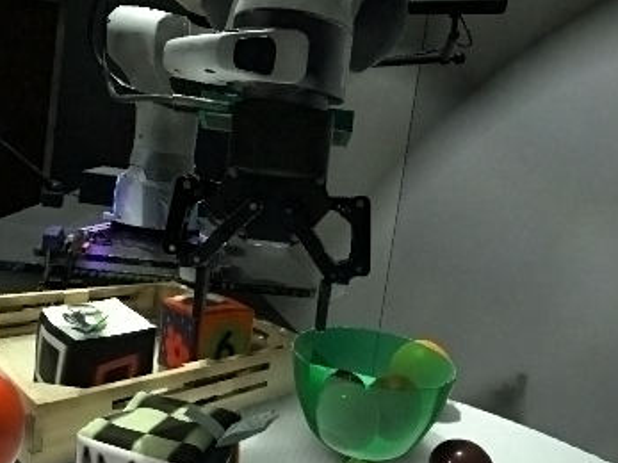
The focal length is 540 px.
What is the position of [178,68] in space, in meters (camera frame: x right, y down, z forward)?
(-0.082, -0.104, 0.333)

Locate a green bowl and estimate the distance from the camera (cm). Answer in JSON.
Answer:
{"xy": [405, 422], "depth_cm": 44.5}

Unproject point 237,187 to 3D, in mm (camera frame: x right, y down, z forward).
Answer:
(-51, -33, 385)

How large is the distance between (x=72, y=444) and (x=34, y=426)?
37 mm

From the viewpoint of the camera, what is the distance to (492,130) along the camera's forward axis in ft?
5.661

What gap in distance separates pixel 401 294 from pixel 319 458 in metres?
1.728

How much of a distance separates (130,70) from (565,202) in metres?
1.136

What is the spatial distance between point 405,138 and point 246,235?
6.366 ft

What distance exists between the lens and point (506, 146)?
1.658 m

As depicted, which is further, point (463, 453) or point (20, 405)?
point (463, 453)

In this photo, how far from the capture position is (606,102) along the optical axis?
133.3cm

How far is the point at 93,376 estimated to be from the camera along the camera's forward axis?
46.3 cm

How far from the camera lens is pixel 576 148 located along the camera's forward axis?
1.411 m

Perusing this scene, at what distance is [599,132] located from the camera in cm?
134.7

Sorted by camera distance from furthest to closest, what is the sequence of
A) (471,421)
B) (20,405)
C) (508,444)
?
(471,421), (508,444), (20,405)

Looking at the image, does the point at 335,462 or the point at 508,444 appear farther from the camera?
the point at 508,444

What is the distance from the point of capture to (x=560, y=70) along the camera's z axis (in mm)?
1480

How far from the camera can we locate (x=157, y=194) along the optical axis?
954mm
